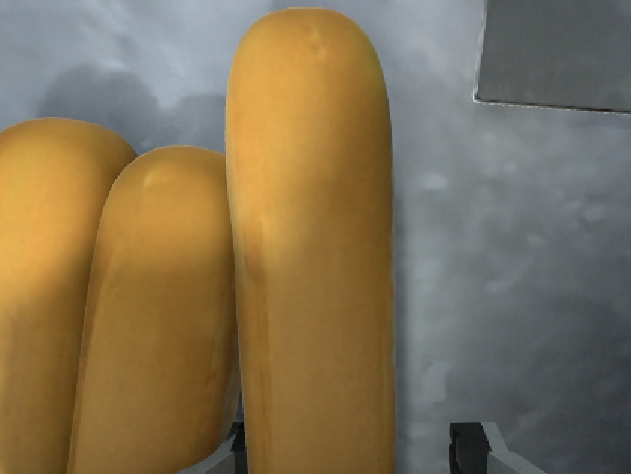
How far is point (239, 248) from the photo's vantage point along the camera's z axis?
0.13 metres

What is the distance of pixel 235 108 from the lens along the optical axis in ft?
0.40

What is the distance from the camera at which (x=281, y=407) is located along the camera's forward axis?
0.13m

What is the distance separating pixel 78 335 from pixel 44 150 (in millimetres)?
49

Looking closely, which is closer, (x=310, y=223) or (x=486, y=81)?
(x=310, y=223)

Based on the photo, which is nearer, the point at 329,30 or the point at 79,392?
the point at 329,30

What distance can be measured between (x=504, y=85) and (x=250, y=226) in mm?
88

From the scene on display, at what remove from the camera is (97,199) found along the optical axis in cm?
13.4

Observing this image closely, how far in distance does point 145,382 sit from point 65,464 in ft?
0.13

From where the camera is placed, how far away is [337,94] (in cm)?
11.6

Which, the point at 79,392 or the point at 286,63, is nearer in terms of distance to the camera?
the point at 286,63

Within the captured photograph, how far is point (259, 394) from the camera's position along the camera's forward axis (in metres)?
0.14

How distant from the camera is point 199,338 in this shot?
5.27 inches

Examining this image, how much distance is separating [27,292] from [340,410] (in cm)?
8.5

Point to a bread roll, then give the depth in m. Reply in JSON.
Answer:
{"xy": [344, 447], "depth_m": 0.134}

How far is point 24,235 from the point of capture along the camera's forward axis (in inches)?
5.08

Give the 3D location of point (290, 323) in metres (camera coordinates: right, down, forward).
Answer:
(-0.006, 0.022, 0.127)

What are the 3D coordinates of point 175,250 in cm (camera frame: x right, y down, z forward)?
(-3.5, 0.3, 12.8)
